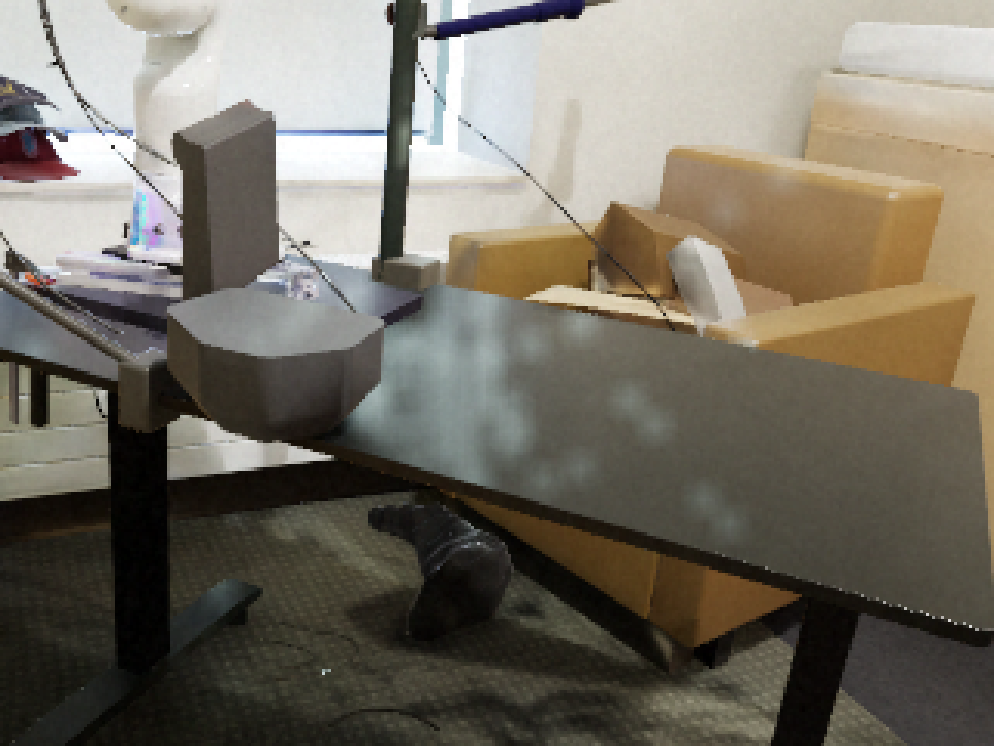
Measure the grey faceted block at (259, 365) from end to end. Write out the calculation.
Real size ≈ 21.6 cm
Edge pixels: (167, 365), (380, 365)
Size in the image = 380 − 167 = 213 px
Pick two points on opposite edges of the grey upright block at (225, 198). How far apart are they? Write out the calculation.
Real size ≈ 11.6 cm
Edge pixels: (180, 202), (278, 194)
Size in the image = √((278 − 180)² + (202 − 194)²) = 98 px
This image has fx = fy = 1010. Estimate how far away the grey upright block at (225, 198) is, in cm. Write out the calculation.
Depth = focal length × real size ÷ size in the image = 1010 × 11.6 ÷ 98 = 119.6 cm
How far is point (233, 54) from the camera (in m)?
2.361
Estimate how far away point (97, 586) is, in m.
2.042
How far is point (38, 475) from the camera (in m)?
2.019
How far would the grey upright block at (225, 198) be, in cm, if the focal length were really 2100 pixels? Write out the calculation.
Depth = focal length × real size ÷ size in the image = 2100 × 11.6 ÷ 98 = 248.6 cm
